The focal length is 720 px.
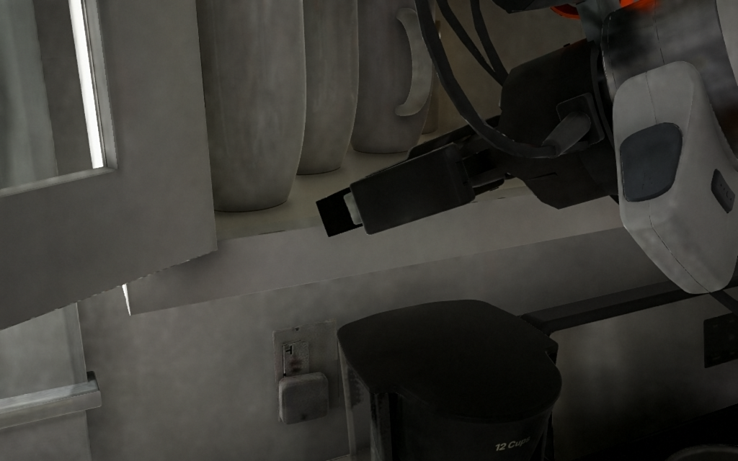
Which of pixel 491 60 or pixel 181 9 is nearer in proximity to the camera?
pixel 181 9

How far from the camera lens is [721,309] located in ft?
3.09

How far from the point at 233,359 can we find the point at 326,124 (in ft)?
1.22

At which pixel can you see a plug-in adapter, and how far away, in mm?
[313,399], 841 mm

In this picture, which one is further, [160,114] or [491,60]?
[491,60]

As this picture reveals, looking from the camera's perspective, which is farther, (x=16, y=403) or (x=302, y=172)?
(x=16, y=403)

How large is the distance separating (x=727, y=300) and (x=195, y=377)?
0.61m

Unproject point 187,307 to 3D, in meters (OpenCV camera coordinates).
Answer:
(-0.196, 0.083, 0.785)

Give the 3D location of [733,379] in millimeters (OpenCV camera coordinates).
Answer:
(485, 198, 965)

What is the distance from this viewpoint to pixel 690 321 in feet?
3.02

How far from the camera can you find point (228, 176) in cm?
46.9

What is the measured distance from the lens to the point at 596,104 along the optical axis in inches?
12.12

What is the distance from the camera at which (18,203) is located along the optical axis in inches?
12.31

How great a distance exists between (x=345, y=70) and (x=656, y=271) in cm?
69.7

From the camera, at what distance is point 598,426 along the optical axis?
87.2cm

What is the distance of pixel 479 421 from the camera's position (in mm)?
604

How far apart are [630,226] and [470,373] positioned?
41.7 centimetres

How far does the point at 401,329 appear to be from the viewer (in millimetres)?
754
